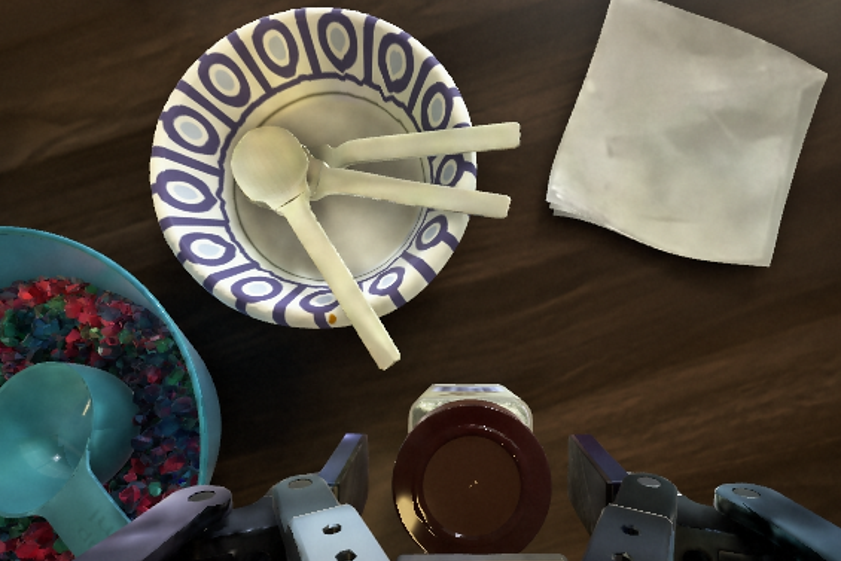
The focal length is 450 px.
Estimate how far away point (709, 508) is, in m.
0.104
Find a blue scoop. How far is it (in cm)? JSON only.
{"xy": [69, 433], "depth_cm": 21.0}
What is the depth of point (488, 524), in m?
0.123
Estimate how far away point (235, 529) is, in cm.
9.5
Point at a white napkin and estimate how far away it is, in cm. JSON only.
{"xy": [689, 146], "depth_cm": 23.1}
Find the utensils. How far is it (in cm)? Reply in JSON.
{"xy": [279, 156], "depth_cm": 22.9}
